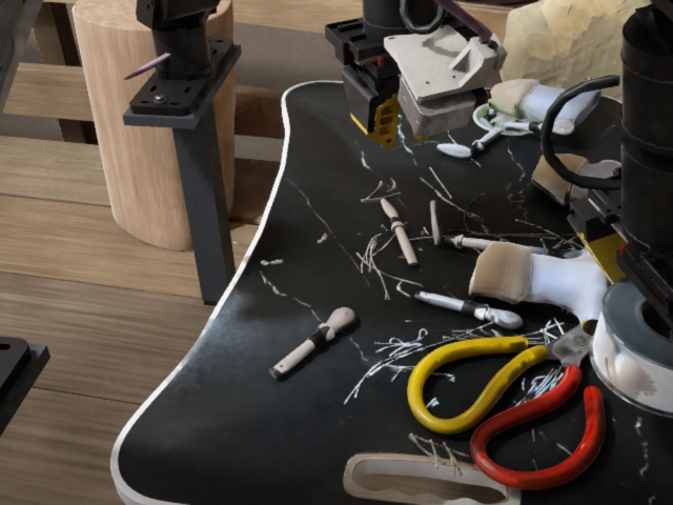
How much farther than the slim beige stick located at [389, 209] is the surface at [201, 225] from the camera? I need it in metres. 0.342 meters
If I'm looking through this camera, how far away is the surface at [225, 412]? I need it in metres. 0.498 meters
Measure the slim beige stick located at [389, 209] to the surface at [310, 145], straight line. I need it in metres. 0.154 meters
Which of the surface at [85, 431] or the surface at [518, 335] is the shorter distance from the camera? the surface at [518, 335]
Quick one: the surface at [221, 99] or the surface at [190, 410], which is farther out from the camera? the surface at [221, 99]
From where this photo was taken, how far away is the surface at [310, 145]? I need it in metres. 0.782 meters
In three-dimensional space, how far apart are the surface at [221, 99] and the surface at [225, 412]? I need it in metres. 0.719 meters
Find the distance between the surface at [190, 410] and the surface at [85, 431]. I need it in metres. 0.483 meters
